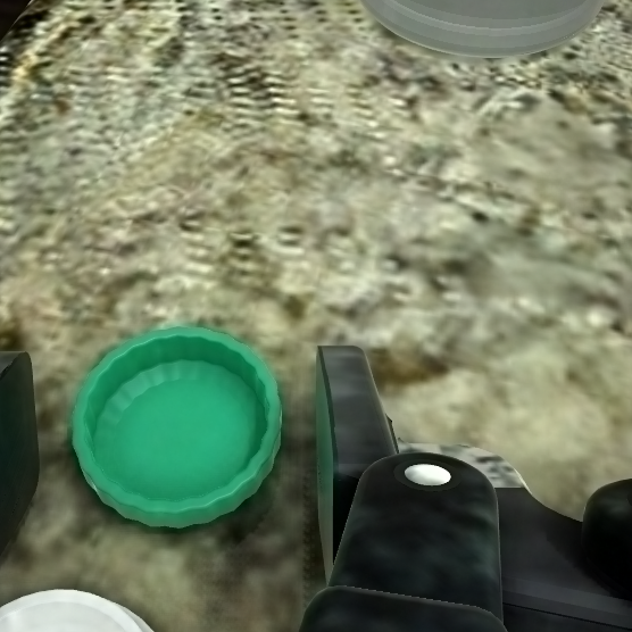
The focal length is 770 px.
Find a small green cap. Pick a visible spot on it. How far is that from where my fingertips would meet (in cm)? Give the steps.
Where the fingertips would meet: at (177, 411), depth ~ 11.5 cm
Small green cap: at (179, 454), depth ~ 12.1 cm
Forward = object depth - fingertip depth = 12.1 - 11.5 = 0.6 cm
Right of the fingertips ~ 0.0 cm
Down from the fingertips ~ 0.8 cm
Distance = sqrt(forward**2 + right**2 + down**2) = sqrt(0.6**2 + 0.0**2 + 0.8**2) = 1.0 cm
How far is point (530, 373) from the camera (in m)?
0.132
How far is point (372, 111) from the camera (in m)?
0.177
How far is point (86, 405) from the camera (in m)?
0.117
